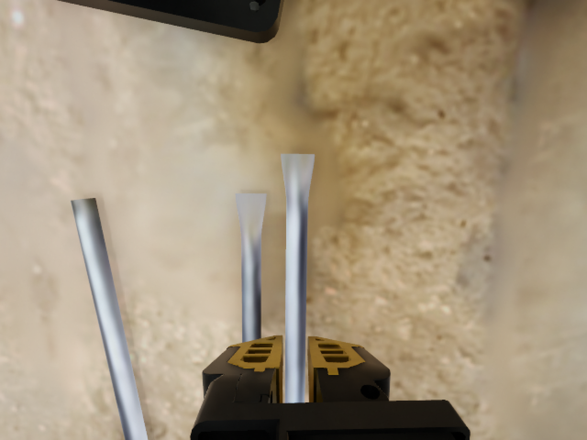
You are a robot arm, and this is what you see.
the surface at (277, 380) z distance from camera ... 4 inches
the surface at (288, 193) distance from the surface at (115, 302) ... 5 inches
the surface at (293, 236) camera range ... 5 inches
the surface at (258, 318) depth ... 6 inches
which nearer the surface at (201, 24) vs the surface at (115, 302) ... the surface at (201, 24)
